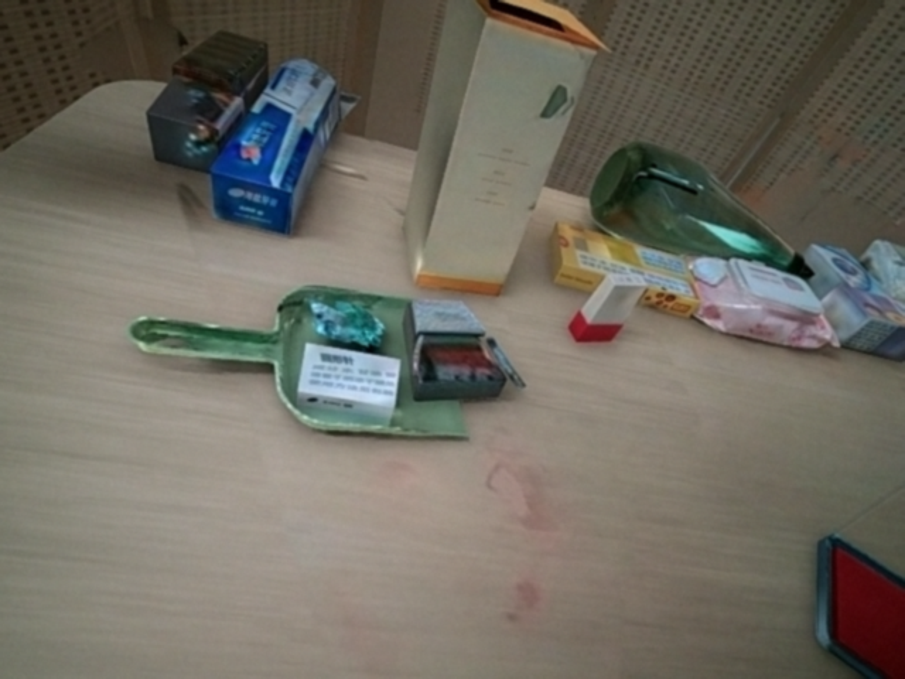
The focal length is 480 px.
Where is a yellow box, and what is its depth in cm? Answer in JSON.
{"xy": [573, 262], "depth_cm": 44.6}
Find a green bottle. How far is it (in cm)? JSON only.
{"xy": [678, 219], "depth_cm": 47.8}
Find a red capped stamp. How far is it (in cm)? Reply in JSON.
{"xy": [614, 311], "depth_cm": 38.9}
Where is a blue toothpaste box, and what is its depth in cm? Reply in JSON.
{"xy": [267, 149], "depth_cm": 39.8}
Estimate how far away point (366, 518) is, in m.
0.262
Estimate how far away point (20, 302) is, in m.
0.293
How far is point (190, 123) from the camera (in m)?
0.392
